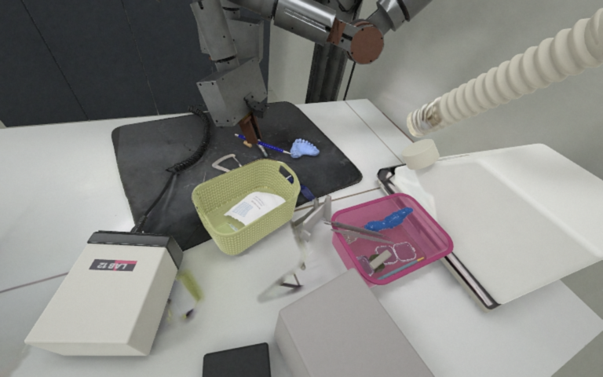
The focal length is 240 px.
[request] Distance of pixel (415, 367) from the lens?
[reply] 25.4cm
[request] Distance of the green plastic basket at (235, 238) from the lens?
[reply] 37.2cm
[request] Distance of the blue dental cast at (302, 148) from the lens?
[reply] 64.0cm
